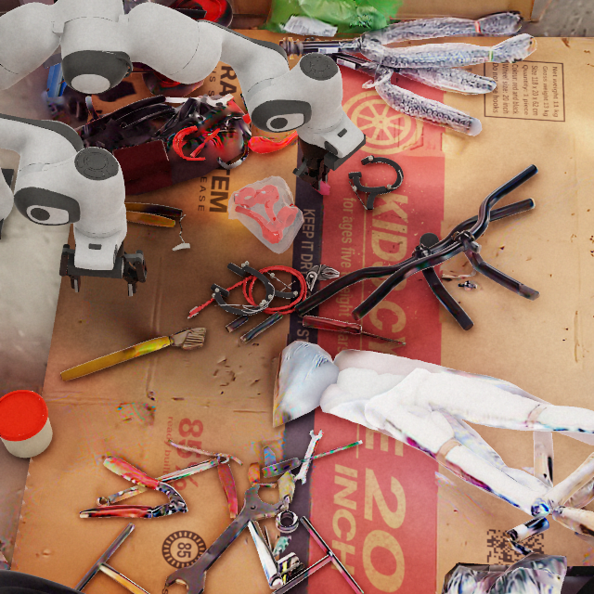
[request] Estimate the distance from the camera to point (476, 439). (in feet) Leave out the unit.
[reply] 13.2
[request] Kindly provide the distance between the bubble wrapped black fork @ (380, 53) and the red handled pliers @ (109, 462). (in feet) Leave out the unit.
[reply] 3.5
[request] What's the distance to the red handled pliers @ (109, 462) from the camera position? (in feet) Leave out the unit.
[reply] 13.3
[request] Checking: how far is point (403, 408) from my camera right now? (in feet) Leave out the unit.
[reply] 13.2
[request] Which is nearer to the camera, would you say: point (340, 135) or point (536, 574)?
[reply] point (536, 574)
[request] What is the depth value of the bubble wrapped black fork @ (380, 53)? (in feet) Leave out the unit.
[reply] 15.0
[request] From the camera, how far is point (473, 408)? (in feet) Leave out the unit.
[reply] 13.2
